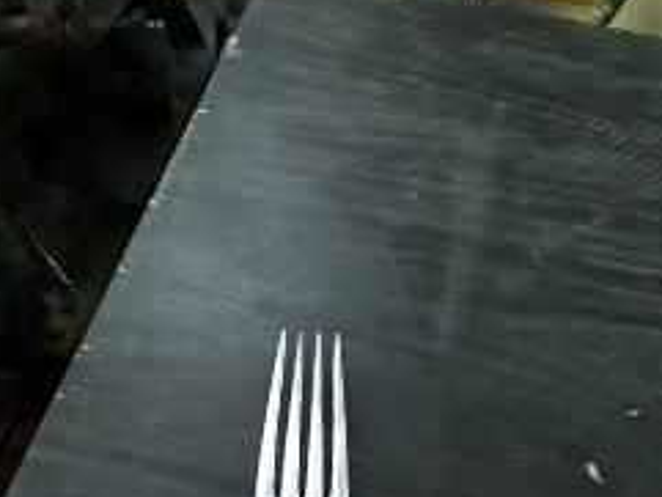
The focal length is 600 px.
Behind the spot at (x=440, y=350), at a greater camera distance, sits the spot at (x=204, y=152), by 2.1in.
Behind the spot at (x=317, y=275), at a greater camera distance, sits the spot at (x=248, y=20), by 4.5in.
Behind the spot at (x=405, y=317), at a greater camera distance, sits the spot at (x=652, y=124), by 4.1in.
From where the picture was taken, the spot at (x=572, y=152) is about 12.1in away.
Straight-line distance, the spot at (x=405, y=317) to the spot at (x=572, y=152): 5.4in.
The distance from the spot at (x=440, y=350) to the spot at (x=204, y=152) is 5.4in.
